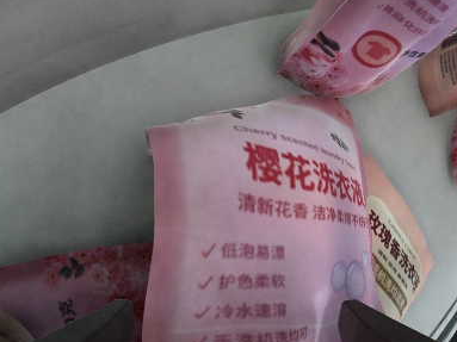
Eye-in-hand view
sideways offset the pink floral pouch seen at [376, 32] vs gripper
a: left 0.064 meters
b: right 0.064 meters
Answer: b: right 0.064 meters
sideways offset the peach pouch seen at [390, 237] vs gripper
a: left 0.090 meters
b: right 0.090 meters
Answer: b: right 0.090 meters
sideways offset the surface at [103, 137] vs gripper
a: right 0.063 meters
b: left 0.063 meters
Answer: b: left 0.063 meters
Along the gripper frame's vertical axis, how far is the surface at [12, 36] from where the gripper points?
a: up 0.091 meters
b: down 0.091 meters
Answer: a: up 0.091 meters
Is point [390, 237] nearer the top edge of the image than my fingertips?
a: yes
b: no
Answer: a: yes
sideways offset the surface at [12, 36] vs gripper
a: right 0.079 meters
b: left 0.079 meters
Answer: b: left 0.079 meters
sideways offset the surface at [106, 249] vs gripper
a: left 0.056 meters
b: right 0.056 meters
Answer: a: left 0.056 meters
